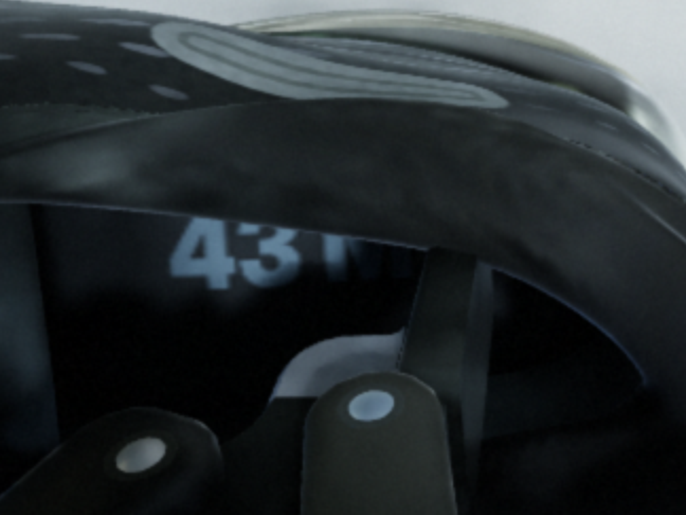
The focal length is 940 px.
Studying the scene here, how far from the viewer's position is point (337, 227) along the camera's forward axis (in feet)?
0.38

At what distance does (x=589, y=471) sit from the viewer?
0.344 feet

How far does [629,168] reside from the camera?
0.10 metres

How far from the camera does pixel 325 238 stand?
168mm

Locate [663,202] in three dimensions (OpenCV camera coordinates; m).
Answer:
(0.035, -0.006, 0.099)

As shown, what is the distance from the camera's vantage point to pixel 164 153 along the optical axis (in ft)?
0.35

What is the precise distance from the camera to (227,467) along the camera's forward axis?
9.2 cm

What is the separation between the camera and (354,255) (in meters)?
0.17

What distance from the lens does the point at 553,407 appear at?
160 millimetres

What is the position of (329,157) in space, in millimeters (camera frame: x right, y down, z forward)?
(-1, -11, 108)

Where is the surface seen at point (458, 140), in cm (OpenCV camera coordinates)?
(1.3, -1.3, 10.3)

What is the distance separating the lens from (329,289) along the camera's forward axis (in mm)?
170
